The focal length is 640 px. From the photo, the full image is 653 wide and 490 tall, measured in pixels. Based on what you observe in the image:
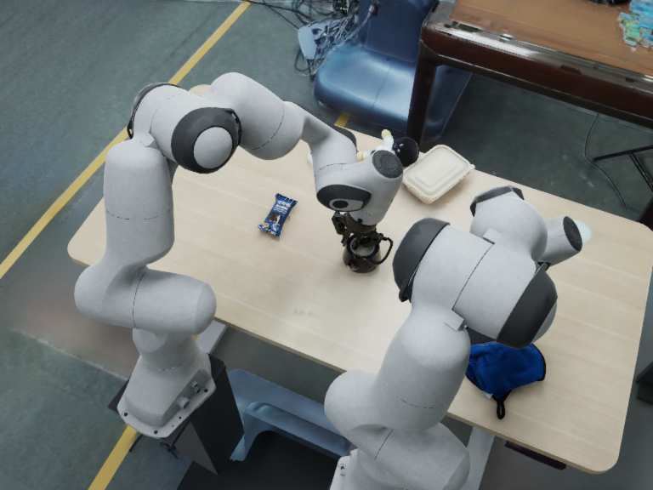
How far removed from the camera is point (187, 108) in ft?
3.229

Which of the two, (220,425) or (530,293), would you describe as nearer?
(530,293)

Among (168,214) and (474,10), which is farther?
(474,10)

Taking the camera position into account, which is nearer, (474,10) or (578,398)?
(578,398)

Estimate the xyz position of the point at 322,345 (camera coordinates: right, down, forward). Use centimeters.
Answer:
(-0.9, 23.3, 148.6)

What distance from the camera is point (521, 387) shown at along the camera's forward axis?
1.433m

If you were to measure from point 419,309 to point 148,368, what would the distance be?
2.324 ft

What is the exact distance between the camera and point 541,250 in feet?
2.930

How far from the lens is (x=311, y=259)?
161.8 cm

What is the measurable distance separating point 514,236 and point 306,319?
0.762 m

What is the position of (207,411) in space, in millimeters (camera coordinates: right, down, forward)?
(-280, 390, 1507)

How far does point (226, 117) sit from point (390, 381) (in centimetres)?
46.8

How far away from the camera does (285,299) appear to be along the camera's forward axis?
1.553 m

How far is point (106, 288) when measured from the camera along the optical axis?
3.599ft

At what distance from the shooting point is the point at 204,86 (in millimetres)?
1965

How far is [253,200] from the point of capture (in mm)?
1721

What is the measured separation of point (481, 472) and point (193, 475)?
89.7cm

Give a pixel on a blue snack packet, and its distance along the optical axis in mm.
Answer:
[280,208], 1671 mm
